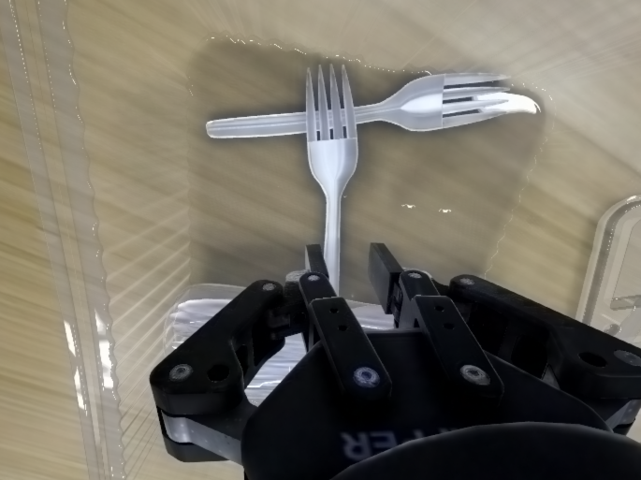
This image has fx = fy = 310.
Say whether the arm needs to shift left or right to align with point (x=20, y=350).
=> left
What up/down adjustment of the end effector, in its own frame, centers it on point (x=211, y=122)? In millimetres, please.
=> up: 71 mm
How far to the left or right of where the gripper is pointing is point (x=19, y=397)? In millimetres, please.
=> left: 240 mm
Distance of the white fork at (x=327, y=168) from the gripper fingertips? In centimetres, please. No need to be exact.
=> 5 cm
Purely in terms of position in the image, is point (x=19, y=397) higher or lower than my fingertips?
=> lower
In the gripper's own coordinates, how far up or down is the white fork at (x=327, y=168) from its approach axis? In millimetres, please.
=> up: 46 mm
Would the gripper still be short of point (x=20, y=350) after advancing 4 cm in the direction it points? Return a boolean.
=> false
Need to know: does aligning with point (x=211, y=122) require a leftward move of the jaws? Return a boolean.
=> true
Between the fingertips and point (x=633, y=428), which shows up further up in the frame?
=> the fingertips
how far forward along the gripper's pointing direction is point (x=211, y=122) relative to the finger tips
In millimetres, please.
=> 25 mm
